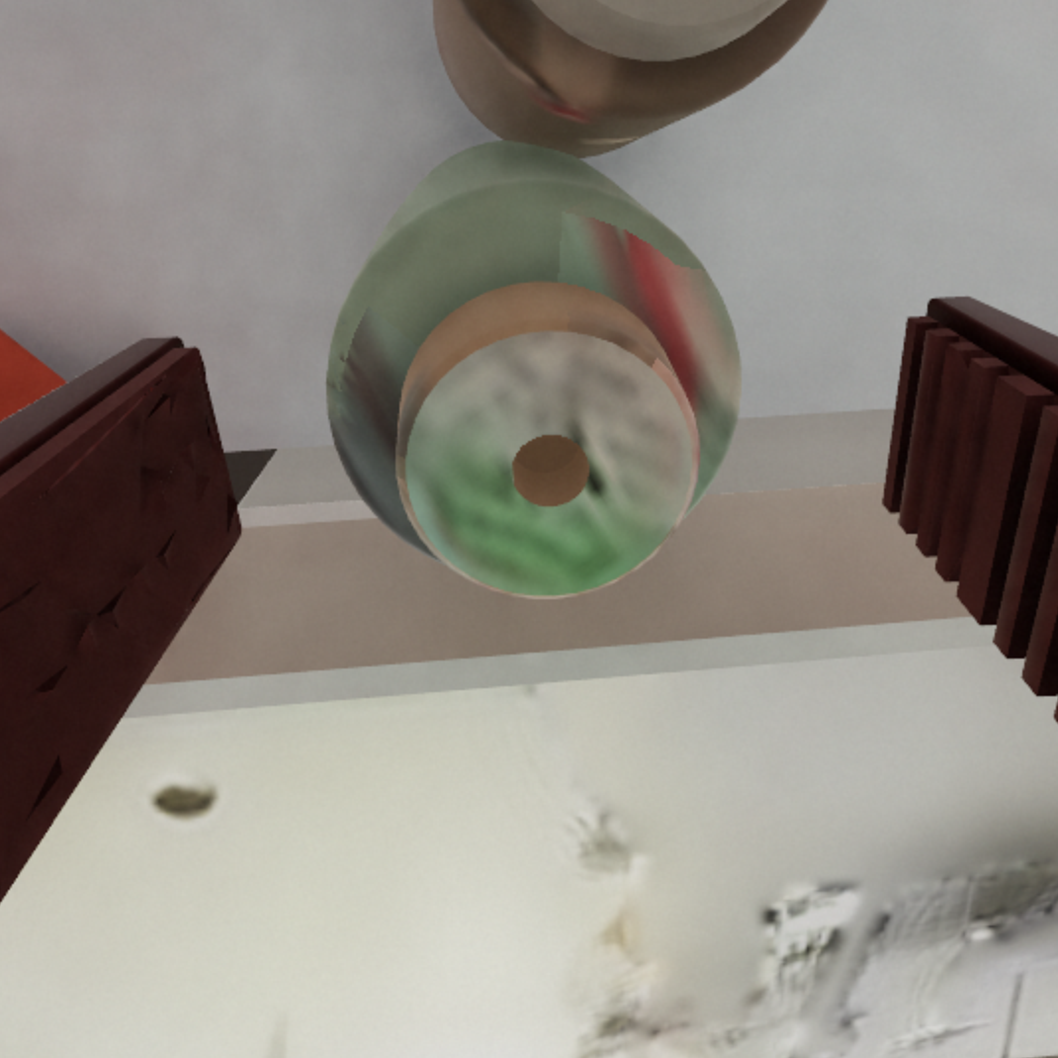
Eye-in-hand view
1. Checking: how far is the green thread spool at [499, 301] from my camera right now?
76 millimetres
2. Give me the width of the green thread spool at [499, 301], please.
43 millimetres
